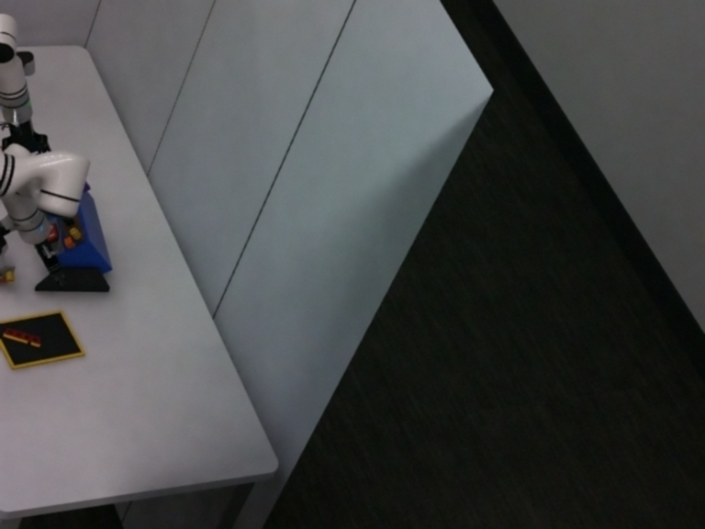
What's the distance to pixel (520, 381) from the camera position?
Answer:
about 5.35 m
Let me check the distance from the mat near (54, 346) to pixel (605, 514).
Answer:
about 1.81 m
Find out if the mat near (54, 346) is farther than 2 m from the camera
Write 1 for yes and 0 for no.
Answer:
1
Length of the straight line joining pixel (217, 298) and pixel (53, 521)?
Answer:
about 0.78 m
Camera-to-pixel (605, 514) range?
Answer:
about 5.13 m
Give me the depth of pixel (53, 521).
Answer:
about 4.53 m
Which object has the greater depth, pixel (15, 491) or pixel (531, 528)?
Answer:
pixel (531, 528)
